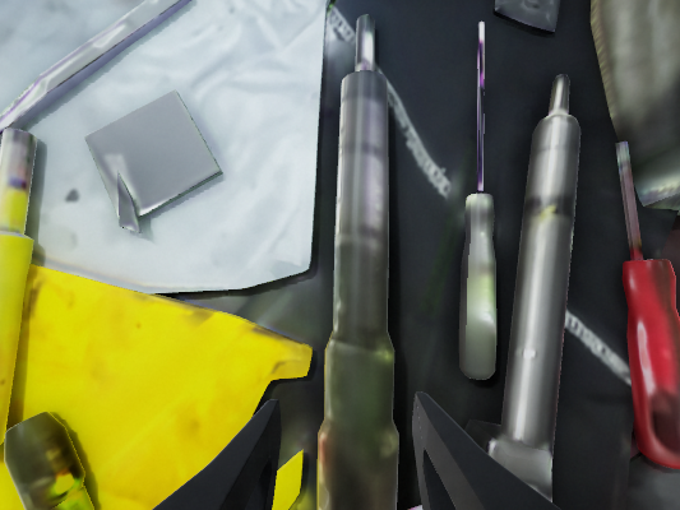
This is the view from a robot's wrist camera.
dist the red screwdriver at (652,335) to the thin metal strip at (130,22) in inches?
9.3 inches.

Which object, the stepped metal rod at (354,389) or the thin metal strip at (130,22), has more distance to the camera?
The thin metal strip.

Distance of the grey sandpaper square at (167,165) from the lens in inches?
5.7 inches.

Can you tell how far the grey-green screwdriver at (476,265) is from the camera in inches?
5.4 inches.

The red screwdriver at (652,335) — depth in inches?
5.4 inches.

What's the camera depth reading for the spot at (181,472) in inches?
5.5 inches.

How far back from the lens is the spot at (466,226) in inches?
5.7 inches.

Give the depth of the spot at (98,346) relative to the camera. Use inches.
5.6 inches.

